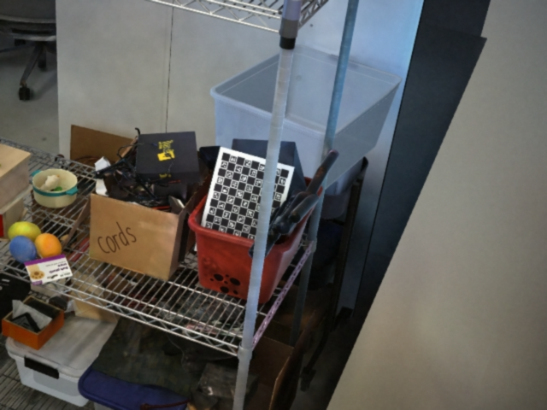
Estimate the distance that separates the black box located at (188, 162) and the cream toy pot located at (57, 199). In centimeters, please. around 46 centimetres
Estimate the distance that separates the point at (320, 313) and the black cables located at (101, 175). In centimeters, please. around 112 centimetres
Estimate the distance that separates the point at (345, 272) and the point at (204, 271). In centimeters, please. around 114 centimetres
Estimate the distance that separates the point at (112, 52) and the point at (367, 272). In centimeters, please. around 137 centimetres
Estimate the distance that separates the point at (0, 186) and the point at (238, 290). In centimeters, please. around 66 centimetres
